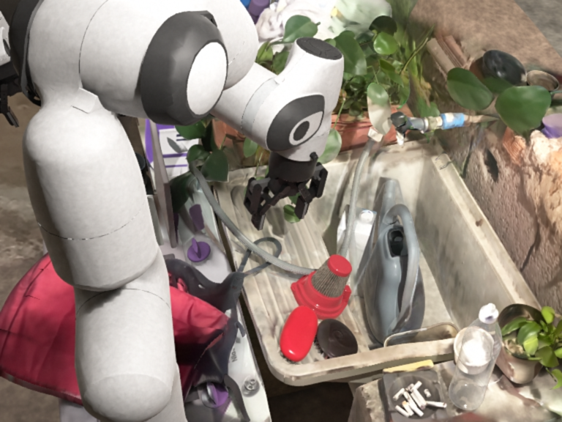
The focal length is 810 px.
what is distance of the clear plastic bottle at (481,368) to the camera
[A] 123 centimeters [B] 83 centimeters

[A] 123 centimeters

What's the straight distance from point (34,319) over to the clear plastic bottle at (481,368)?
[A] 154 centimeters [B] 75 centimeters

[B] 75 centimeters

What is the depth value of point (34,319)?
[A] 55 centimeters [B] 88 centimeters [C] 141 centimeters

[C] 141 centimeters

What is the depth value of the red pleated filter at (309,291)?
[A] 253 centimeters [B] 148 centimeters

[B] 148 centimeters

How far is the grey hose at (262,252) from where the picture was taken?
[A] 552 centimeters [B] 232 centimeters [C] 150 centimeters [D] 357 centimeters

[C] 150 centimeters

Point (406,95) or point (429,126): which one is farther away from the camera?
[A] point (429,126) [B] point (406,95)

[B] point (406,95)

